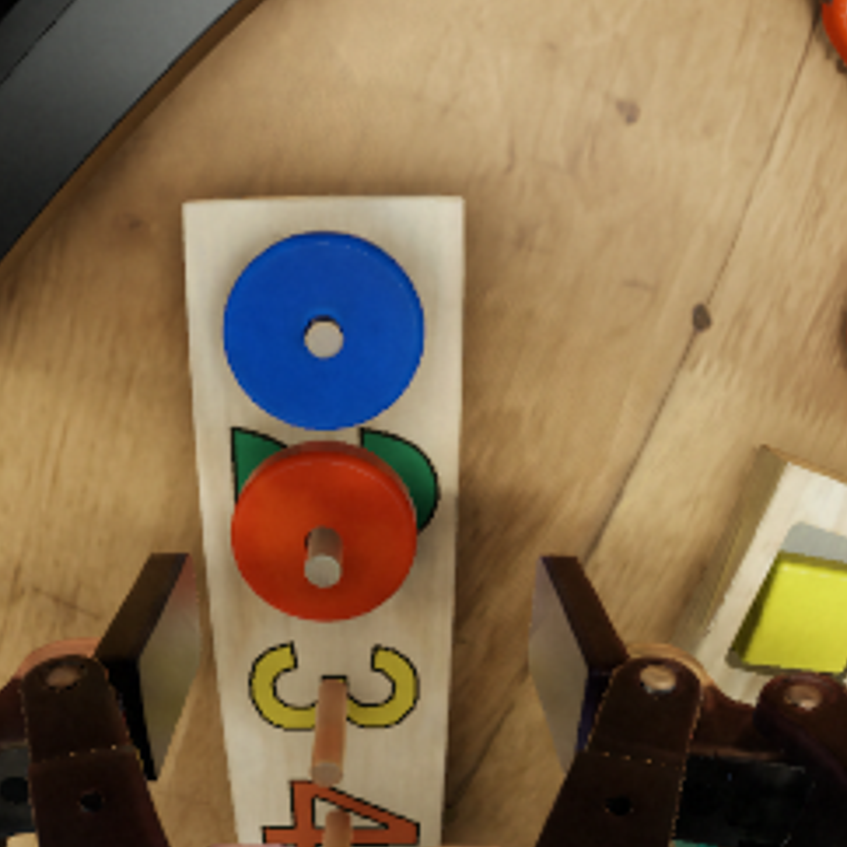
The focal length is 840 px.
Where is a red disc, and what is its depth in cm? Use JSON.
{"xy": [320, 495], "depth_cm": 15.9}
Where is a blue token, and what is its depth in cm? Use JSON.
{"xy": [372, 299], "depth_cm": 14.6}
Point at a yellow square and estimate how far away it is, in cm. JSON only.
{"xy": [824, 635], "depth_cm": 18.3}
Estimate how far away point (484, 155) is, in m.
0.158
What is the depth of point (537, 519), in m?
0.186
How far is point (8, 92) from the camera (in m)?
0.137
